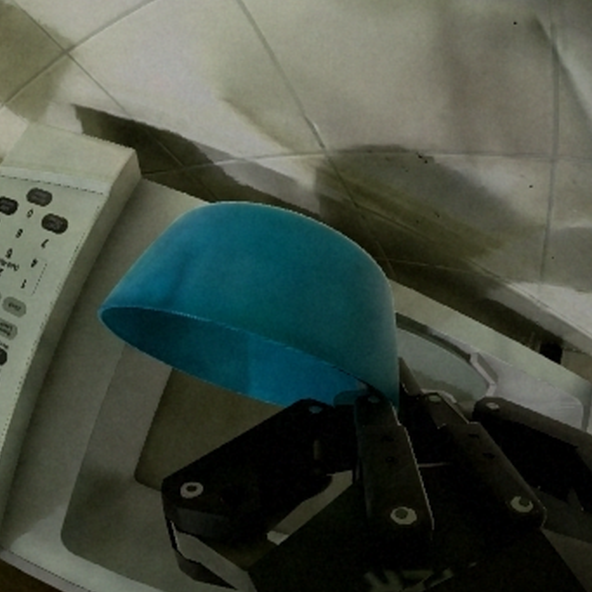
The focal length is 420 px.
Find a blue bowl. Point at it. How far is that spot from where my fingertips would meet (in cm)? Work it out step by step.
Where the fingertips would meet: pixel (379, 379), depth: about 17.3 cm
Blue bowl: pixel (299, 330), depth: about 10.6 cm
Ahead = object depth - fingertip depth = 10.6 - 17.3 = -6.7 cm
Right of the fingertips: about -3.2 cm
Down from the fingertips: about -1.8 cm
Straight-line distance = sqrt(ahead^2 + right^2 + down^2) = sqrt((-6.7)^2 + (-3.2)^2 + (-1.8)^2) = 7.6 cm
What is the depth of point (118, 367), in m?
0.21
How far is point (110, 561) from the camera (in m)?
0.20
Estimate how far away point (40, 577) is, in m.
0.17
